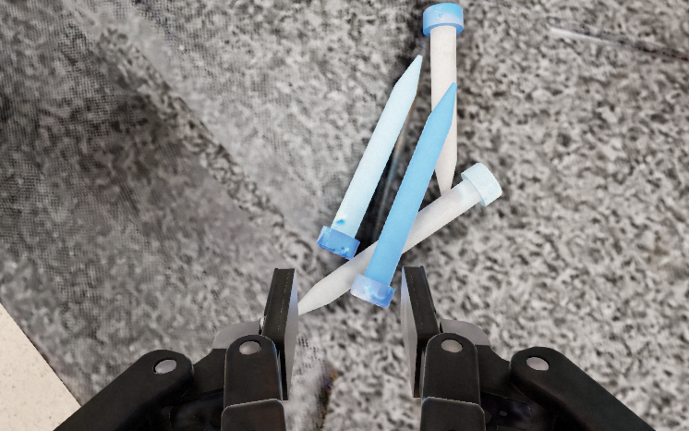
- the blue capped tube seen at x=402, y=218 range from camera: 252 mm.
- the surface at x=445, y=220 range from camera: 261 mm.
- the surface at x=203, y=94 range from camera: 289 mm.
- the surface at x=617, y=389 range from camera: 261 mm.
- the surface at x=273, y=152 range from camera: 283 mm.
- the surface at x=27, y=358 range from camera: 1249 mm.
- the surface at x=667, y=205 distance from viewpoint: 267 mm.
